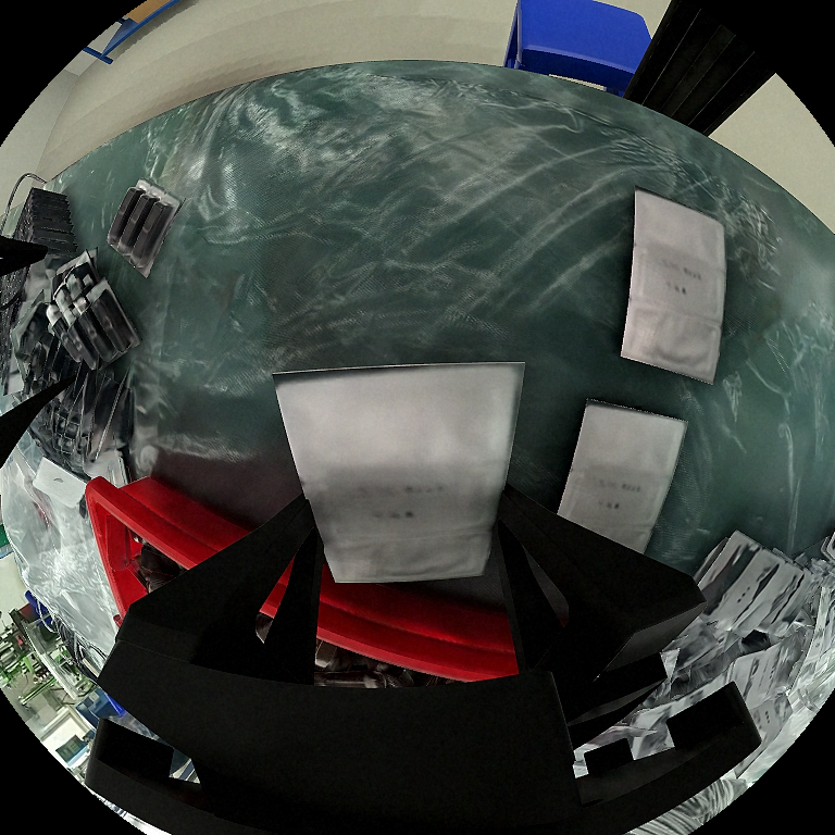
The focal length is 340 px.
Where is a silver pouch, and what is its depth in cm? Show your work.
Location: (415, 474)
Endpoints: (299, 477), (508, 468)
Apparent span = √((508 - 299)² + (477 - 468)²) = 209 px
True span ≈ 5.9 cm
Distance = focal length · true span / apparent span = 340 · 5.9 / 209 = 9.6 cm
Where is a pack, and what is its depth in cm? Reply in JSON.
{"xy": [733, 600], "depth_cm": 13.2}
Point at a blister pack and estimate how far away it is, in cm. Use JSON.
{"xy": [139, 208], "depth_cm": 16.9}
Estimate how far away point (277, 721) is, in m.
0.03
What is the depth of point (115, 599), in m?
0.18
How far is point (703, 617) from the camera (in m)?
0.14
